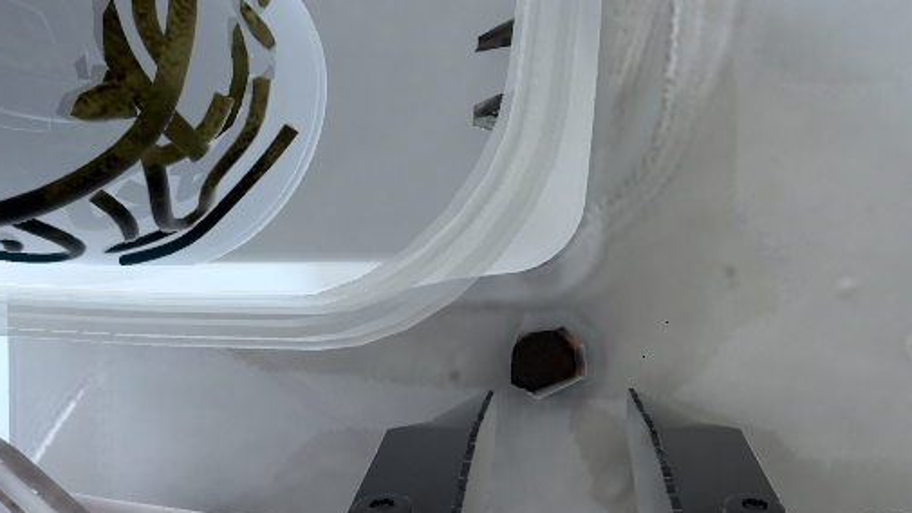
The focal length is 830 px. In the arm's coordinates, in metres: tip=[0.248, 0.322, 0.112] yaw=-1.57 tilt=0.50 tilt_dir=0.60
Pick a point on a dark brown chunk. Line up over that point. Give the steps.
Dark brown chunk: at (562, 353)
Where the gripper would land: (592, 407)
Offset right in the image: about -0.005 m
Offset up in the image: about 0.011 m
Image right, in the arm's axes = (cos(yaw), sin(yaw)) = (cos(-1.57), sin(-1.57)) = (0.001, -1.000)
Image up, in the arm's axes = (-sin(yaw), cos(yaw)) = (1.000, 0.001)
Move = offset right * image right + offset up * image up = -0.005 * (0.001, -1.000) + 0.011 * (1.000, 0.001) = (0.011, 0.005) m
Target = tip + move = (0.248, 0.322) + (0.011, 0.005) = (0.259, 0.327) m
Distance to move = sqrt(0.011^2 + 0.005^2) = 0.012 m
Lined up before moving (within 0.02 m)? 0.012 < 0.02, so yes
